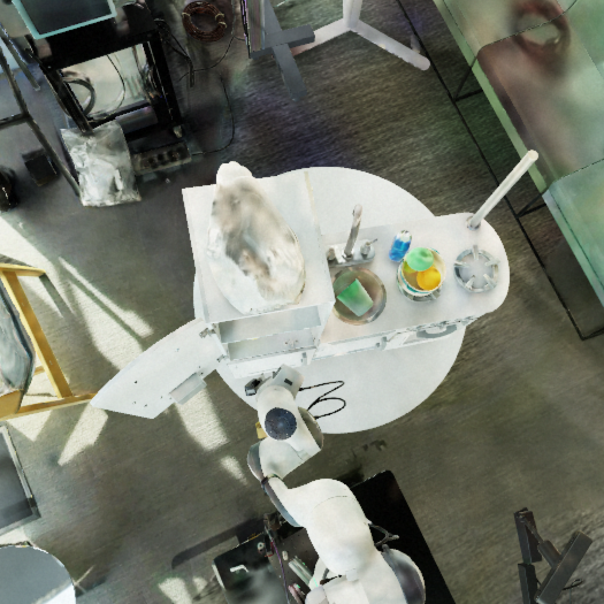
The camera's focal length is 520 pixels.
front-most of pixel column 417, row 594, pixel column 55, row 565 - pixel column 417, row 594
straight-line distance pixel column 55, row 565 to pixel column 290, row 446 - 4.6 ft
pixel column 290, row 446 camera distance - 3.7 ft
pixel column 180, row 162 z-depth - 9.2 ft
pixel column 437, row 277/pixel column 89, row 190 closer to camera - pixel column 437, row 277
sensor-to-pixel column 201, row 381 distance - 4.3 ft
